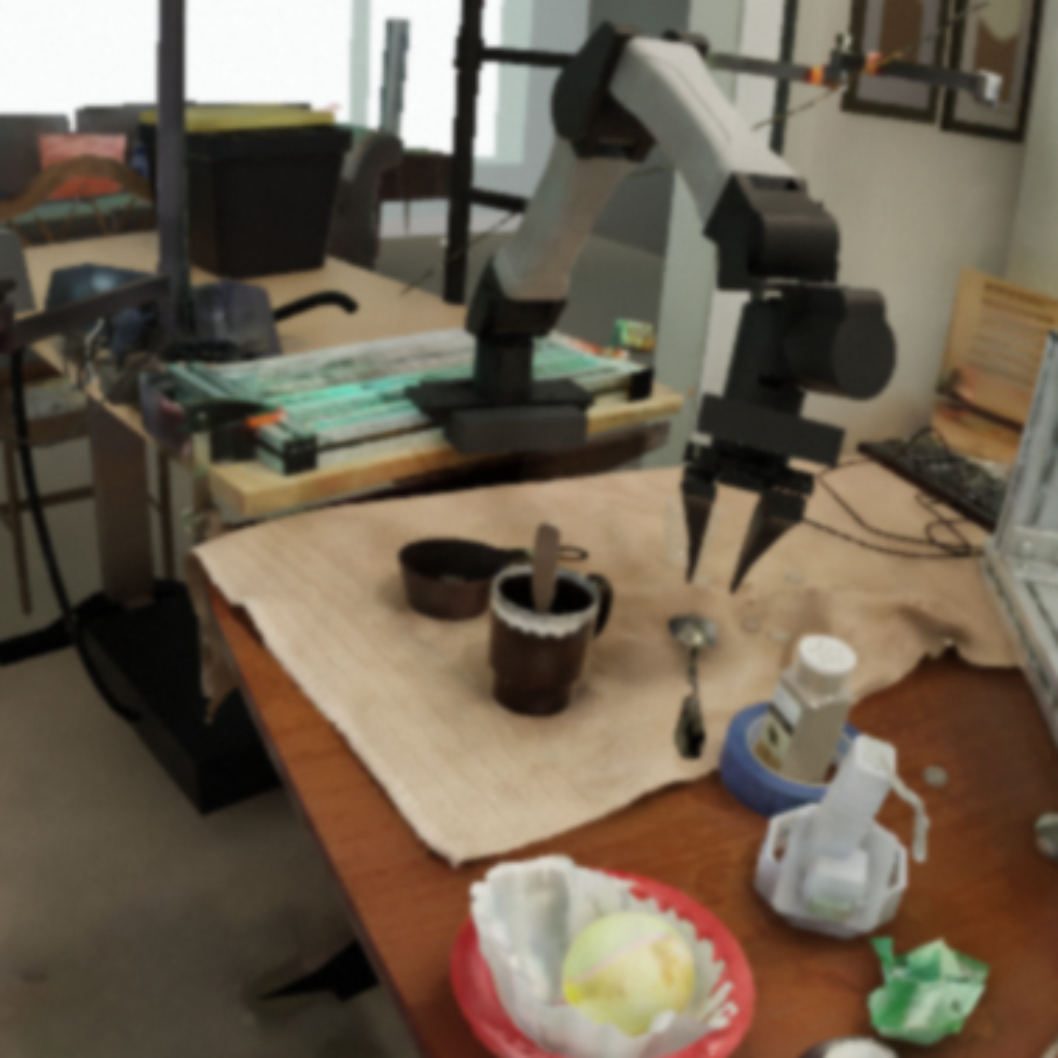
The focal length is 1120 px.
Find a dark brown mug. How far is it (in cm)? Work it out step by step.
Pixel: (558, 659)
Opposite edges: (487, 637), (590, 646)
Apparent size = sqrt((590 - 487)**2 + (646 - 637)**2) = 103 px
Physical size ~ 7.1 cm
Distance from the camera = focal length * physical size / apparent size = 1120 * 7.1 / 103 = 77.2 cm
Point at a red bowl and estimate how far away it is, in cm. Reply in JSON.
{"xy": [513, 1051], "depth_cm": 46.4}
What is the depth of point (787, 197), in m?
0.706
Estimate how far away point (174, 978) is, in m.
1.480
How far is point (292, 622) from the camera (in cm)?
86.5
